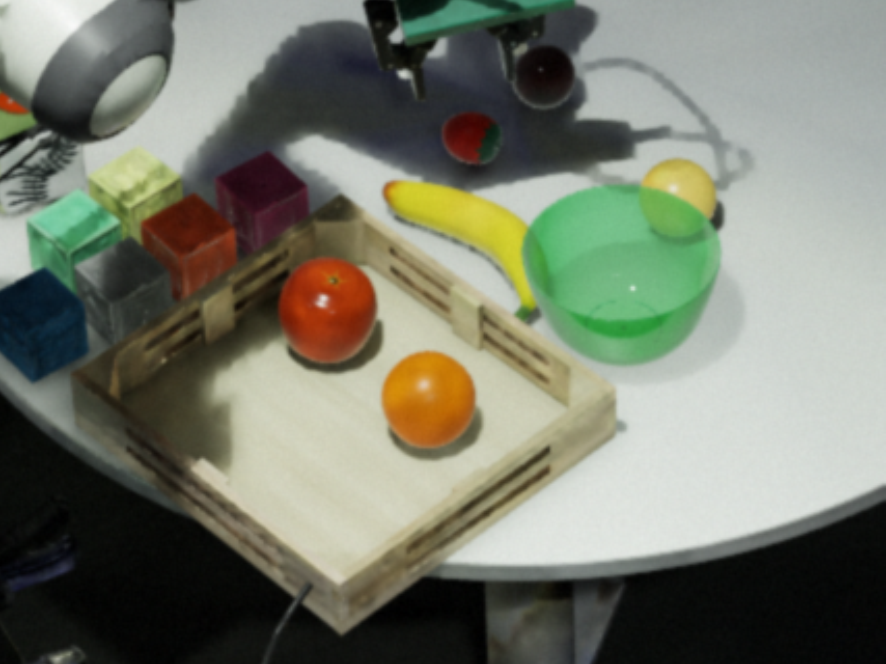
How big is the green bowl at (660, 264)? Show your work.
Real size ≈ 15.0 cm
Opposite edges: (556, 201), (690, 335)
Size in the image = sqrt((690 - 556)^2 + (335 - 201)^2) = 190 px
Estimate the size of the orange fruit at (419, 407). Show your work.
Real size ≈ 7.1 cm
Opposite edges: (394, 433), (462, 365)
Size in the image = sqrt((462 - 394)^2 + (433 - 365)^2) = 96 px
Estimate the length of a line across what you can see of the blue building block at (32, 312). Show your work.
Real size ≈ 7.4 cm
Opposite edges: (16, 282), (61, 366)
Size in the image = sqrt((61 - 16)^2 + (366 - 282)^2) = 95 px
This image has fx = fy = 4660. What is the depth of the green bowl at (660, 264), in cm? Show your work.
Depth = focal length * real size / size in the image = 4660 * 15.0 / 190 = 367.9 cm
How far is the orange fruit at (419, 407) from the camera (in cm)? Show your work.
Depth = focal length * real size / size in the image = 4660 * 7.1 / 96 = 344.6 cm
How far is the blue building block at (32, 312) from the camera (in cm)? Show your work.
Depth = focal length * real size / size in the image = 4660 * 7.4 / 95 = 363.0 cm
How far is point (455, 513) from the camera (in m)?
3.379
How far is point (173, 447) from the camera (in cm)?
342.5
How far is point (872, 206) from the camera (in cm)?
363.9
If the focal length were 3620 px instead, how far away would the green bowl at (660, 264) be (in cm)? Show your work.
Depth = focal length * real size / size in the image = 3620 * 15.0 / 190 = 285.8 cm
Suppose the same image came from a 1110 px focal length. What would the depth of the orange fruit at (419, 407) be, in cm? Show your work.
Depth = focal length * real size / size in the image = 1110 * 7.1 / 96 = 82.1 cm
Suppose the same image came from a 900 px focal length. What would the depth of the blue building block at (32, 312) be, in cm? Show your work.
Depth = focal length * real size / size in the image = 900 * 7.4 / 95 = 70.1 cm
